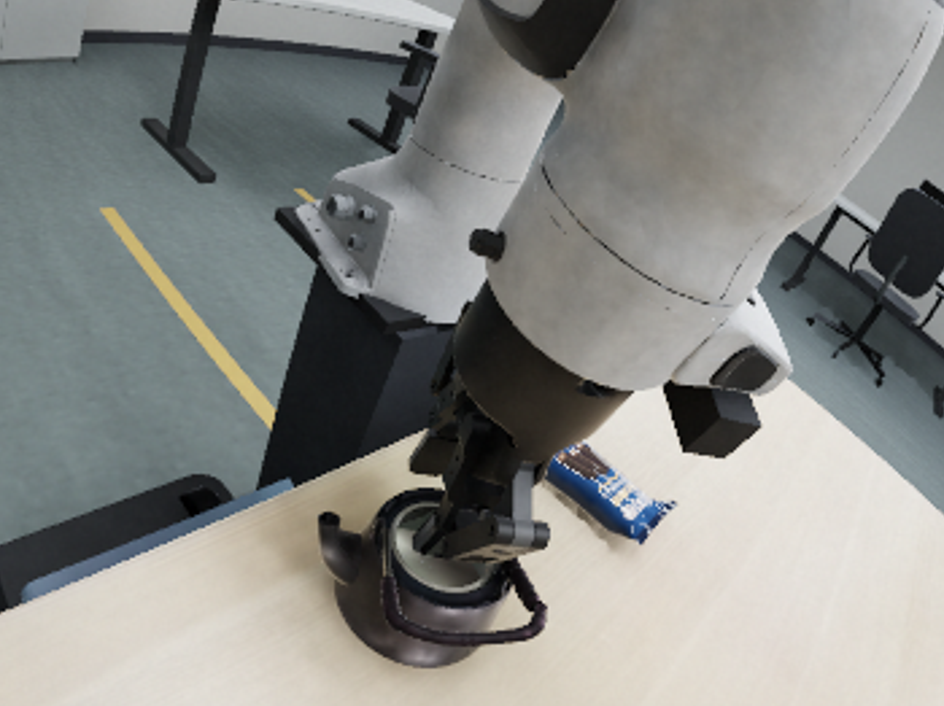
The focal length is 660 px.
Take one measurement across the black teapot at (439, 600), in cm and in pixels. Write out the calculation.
Real size ≈ 10.0 cm
Edge pixels: (404, 490), (460, 662)
Apparent size = √((460 - 404)² + (662 - 490)²) = 181 px
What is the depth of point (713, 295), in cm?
18.8
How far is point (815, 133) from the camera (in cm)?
14.3
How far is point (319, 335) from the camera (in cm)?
66.3
